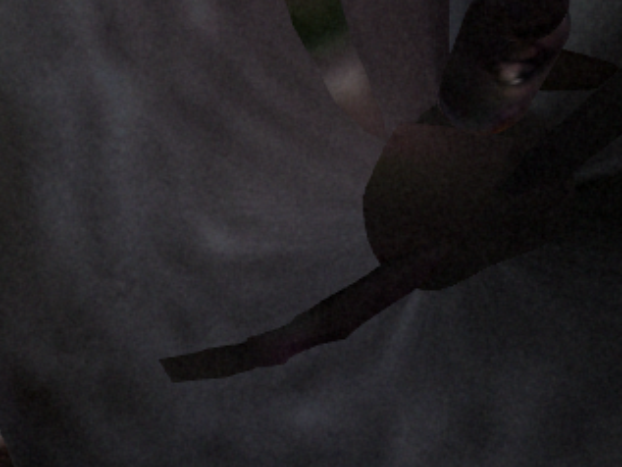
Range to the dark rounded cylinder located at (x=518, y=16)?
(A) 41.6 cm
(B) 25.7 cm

B

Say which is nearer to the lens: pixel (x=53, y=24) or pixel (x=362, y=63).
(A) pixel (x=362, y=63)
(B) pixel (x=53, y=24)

B

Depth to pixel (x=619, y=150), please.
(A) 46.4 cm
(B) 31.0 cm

B

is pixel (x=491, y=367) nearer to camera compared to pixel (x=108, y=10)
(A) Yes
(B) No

B

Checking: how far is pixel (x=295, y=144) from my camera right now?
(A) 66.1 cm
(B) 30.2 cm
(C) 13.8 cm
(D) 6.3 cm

B

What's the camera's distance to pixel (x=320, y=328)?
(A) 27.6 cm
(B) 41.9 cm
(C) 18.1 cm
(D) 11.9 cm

A

